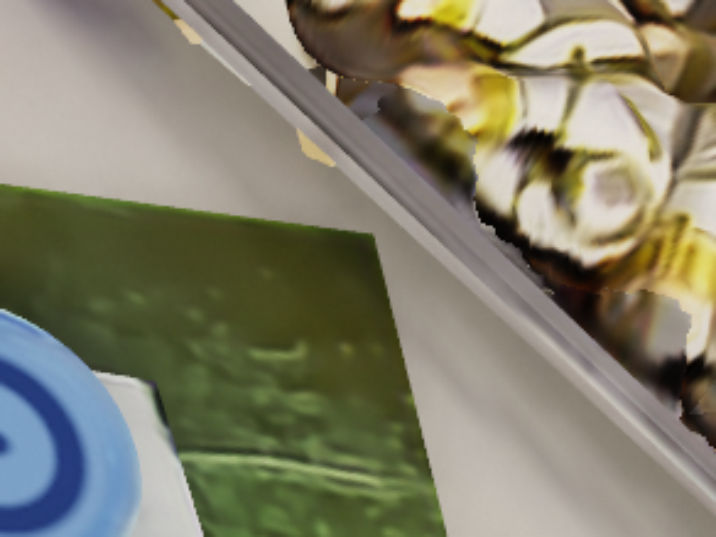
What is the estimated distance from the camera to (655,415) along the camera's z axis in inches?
17.67

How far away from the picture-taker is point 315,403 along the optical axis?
1.476ft

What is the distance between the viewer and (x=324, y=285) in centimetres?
45.9

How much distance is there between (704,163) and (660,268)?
1.1cm

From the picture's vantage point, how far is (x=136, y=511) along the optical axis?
42.0 cm

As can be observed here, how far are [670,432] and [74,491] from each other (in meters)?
0.060

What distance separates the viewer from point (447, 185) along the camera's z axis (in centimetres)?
46.8

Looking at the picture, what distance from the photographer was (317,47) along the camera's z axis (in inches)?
18.39

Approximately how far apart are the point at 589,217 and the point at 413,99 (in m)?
0.020

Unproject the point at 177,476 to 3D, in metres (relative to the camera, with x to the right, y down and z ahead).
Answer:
(-0.016, 0.018, 0.432)

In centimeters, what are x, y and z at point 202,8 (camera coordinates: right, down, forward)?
(-1.4, -2.3, 44.8)

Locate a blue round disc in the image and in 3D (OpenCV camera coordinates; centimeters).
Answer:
(40, 462), at (-2.7, 1.6, 41.8)

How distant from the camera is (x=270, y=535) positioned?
0.438 metres

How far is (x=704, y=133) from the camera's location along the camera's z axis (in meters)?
0.471

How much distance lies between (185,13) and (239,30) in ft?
0.060
